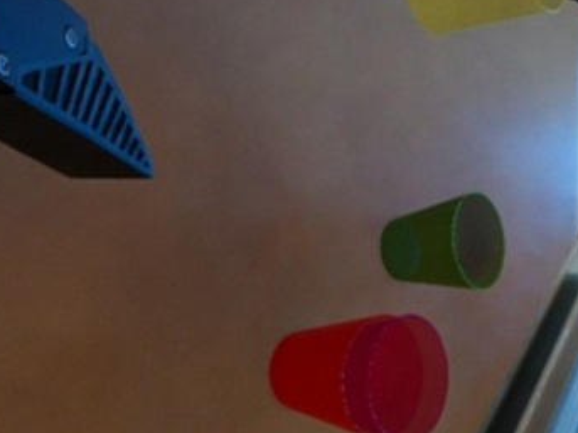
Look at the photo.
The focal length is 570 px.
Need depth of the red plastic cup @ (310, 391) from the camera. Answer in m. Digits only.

0.338

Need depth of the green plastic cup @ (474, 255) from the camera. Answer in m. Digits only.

0.462

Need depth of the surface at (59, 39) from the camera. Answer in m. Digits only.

0.151

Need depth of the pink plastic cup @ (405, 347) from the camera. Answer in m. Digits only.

0.364

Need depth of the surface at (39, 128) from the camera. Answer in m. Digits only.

0.156

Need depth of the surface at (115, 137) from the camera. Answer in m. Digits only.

0.175

